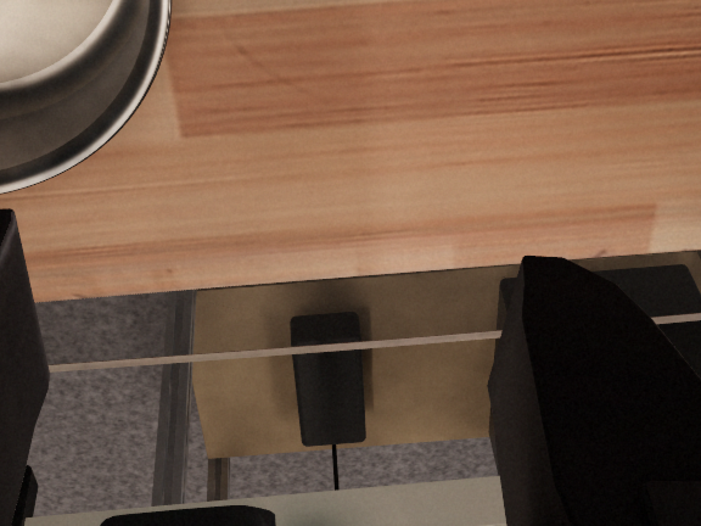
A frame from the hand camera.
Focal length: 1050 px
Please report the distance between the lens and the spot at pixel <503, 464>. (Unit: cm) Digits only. 11.6
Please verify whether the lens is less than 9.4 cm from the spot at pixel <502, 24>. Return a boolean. False
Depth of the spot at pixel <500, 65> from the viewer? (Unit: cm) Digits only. 23.8
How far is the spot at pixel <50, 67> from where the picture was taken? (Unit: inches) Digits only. 8.9
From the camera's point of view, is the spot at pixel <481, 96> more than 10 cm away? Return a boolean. True
